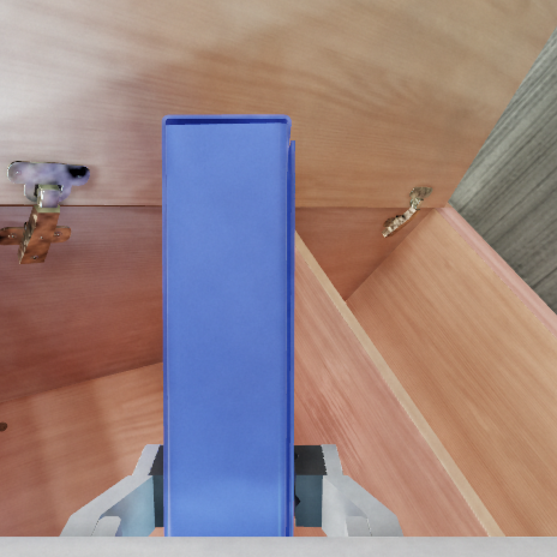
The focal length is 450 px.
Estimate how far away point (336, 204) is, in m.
0.637
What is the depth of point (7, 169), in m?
0.349
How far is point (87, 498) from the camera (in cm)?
57.7
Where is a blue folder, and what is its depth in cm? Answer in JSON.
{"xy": [217, 294], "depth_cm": 13.0}
